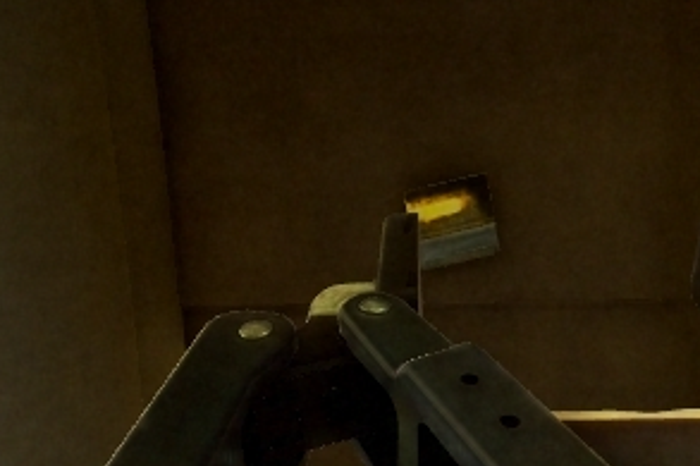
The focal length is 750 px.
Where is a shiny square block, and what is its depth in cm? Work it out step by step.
Pixel: (455, 230)
Edges: (444, 182), (462, 262)
Size in pixels = sqrt((462 - 444)^2 + (262 - 182)^2) = 82 px
Actual size ≈ 4.4 cm
Depth = focal length * actual size / size in pixels = 750 * 4.4 / 82 = 40.2 cm
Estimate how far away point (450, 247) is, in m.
0.39
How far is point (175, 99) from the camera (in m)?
0.38
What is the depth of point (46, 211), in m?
0.26
